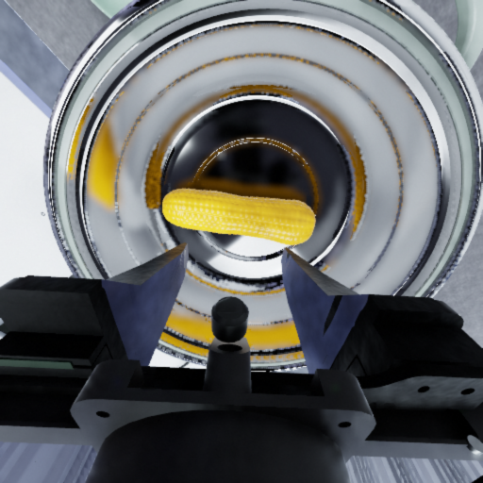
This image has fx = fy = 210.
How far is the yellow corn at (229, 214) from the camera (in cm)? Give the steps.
Real span: about 12.7 cm
Edges: (162, 207), (314, 225)
Span in the image = sqrt((314 - 162)^2 + (225 - 207)^2) = 153 px
Distance = focal length * real span / span in the image = 210 * 12.7 / 153 = 17.4 cm
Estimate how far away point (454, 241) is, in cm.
12.1
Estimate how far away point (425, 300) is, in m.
0.064
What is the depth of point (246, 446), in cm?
3.4
